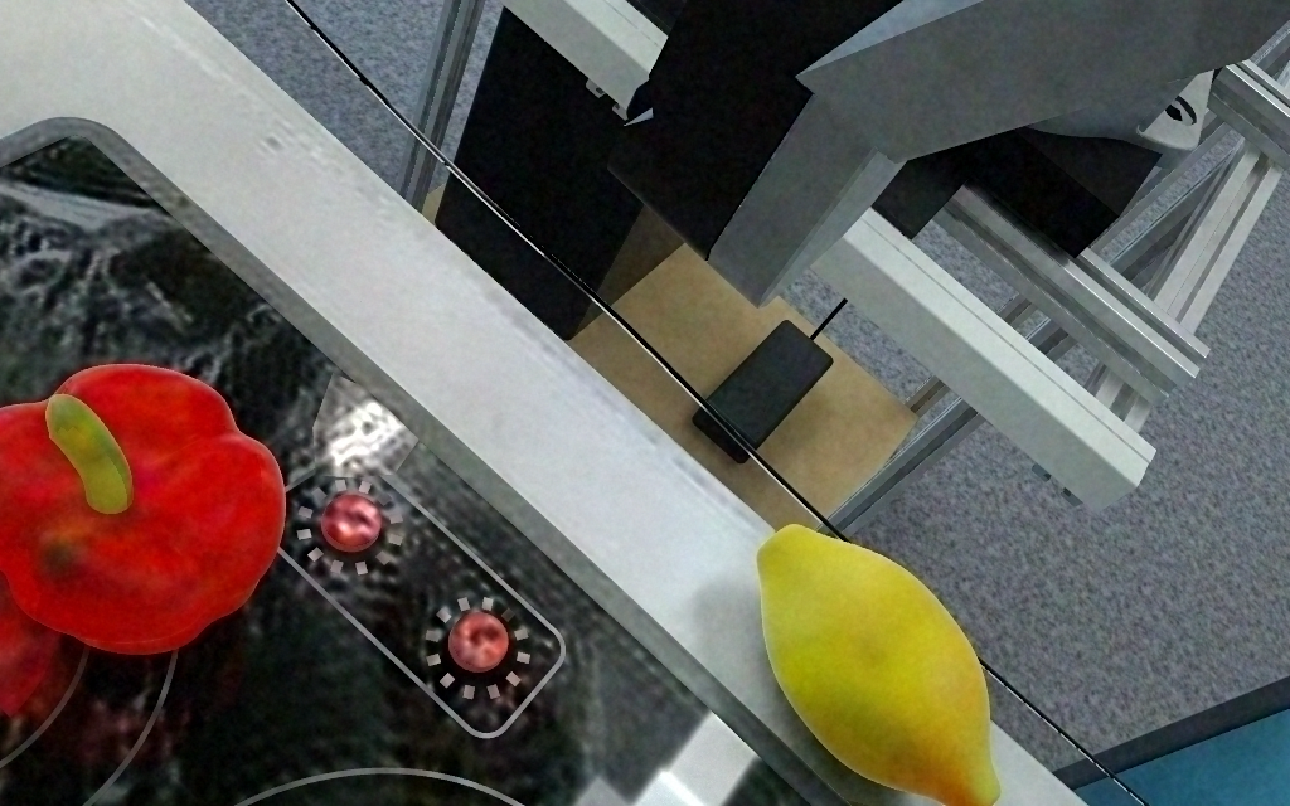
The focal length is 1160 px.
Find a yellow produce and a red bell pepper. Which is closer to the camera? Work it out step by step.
Yellow produce: pixel (852, 625), depth ≈ 23.6 cm
Red bell pepper: pixel (193, 511), depth ≈ 18.1 cm
Depths: 18.1 < 23.6
Answer: red bell pepper
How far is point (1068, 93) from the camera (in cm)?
5.7
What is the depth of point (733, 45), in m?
0.068
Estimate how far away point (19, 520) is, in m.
0.173
